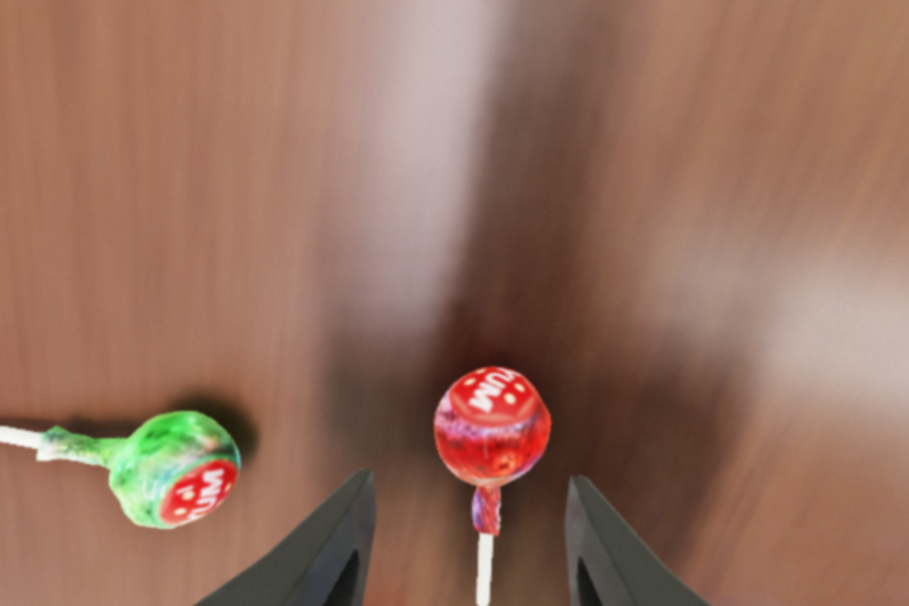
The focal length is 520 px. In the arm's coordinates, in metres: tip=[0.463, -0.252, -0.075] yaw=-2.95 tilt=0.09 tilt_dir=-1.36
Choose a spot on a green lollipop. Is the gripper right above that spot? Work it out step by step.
Green lollipop: at (189, 446)
Where the gripper would land: (471, 481)
Error right in the image ~ -0.063 m
Error up in the image ~ 0.003 m
Image right, in the arm's axes = (cos(yaw), sin(yaw)) = (cos(-2.95), sin(-2.95)) = (-0.982, -0.190)
Image up, in the arm's axes = (-sin(yaw), cos(yaw)) = (0.190, -0.982)
Move = error right * image right + error up * image up = -0.063 * (-0.982, -0.190) + 0.003 * (0.190, -0.982) = (0.062, 0.009) m
New position = tip + move = (0.463, -0.252) + (0.062, 0.009) = (0.525, -0.243) m
Length of the move = sqrt(0.062**2 + 0.009**2) = 0.063 m
Lined up (within 0.02 m)? 0.063 >= 0.02, so no
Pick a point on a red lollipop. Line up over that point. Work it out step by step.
Red lollipop: at (498, 404)
Where the gripper would land: (471, 481)
Error right in the image ~ 0.006 m
Error up in the image ~ 0.018 m
Image right, in the arm's axes = (cos(yaw), sin(yaw)) = (cos(-2.95), sin(-2.95)) = (-0.982, -0.190)
Image up, in the arm's axes = (-sin(yaw), cos(yaw)) = (0.190, -0.982)
Move = error right * image right + error up * image up = 0.006 * (-0.982, -0.190) + 0.018 * (0.190, -0.982) = (-0.002, -0.019) m
New position = tip + move = (0.463, -0.252) + (-0.002, -0.019) = (0.461, -0.271) m
Length of the move = sqrt((-0.002)**2 + (-0.019)**2) = 0.019 m
Already lined up (within 0.02 m)? 0.019 < 0.02, so yes
